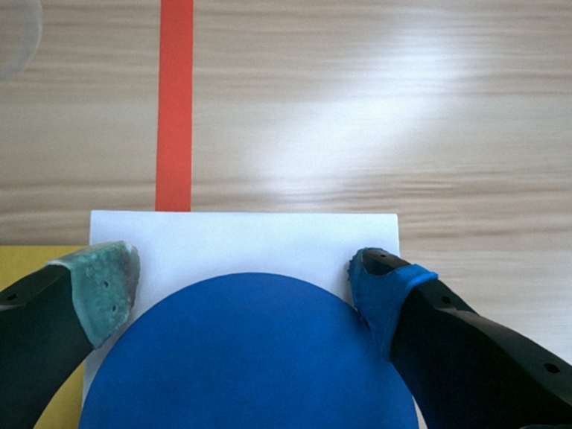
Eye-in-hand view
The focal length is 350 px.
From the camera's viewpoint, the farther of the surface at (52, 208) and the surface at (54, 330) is the surface at (52, 208).
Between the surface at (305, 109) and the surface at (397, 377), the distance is 15.6 centimeters.
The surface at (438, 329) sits 8.1 centimeters from the camera.
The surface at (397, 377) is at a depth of 11.8 centimeters.
